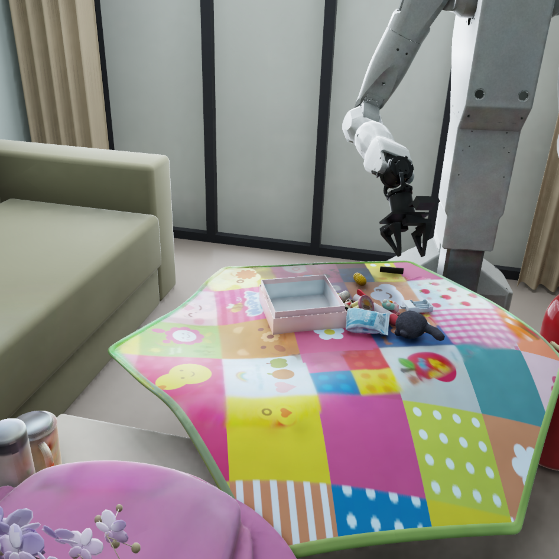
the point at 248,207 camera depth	10.7 ft
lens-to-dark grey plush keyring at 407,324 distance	5.0 ft
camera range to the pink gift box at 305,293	5.7 ft
